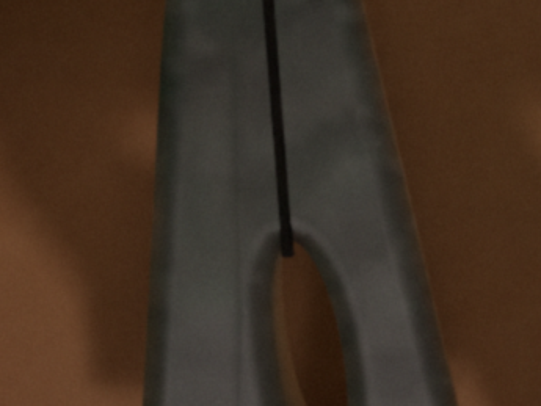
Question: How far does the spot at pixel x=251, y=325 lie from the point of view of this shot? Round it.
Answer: Approx. 6 cm

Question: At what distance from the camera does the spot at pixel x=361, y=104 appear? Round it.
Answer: Approx. 6 cm

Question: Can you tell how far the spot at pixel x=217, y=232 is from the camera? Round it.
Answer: Approx. 6 cm

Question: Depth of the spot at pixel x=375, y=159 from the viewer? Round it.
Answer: Approx. 6 cm

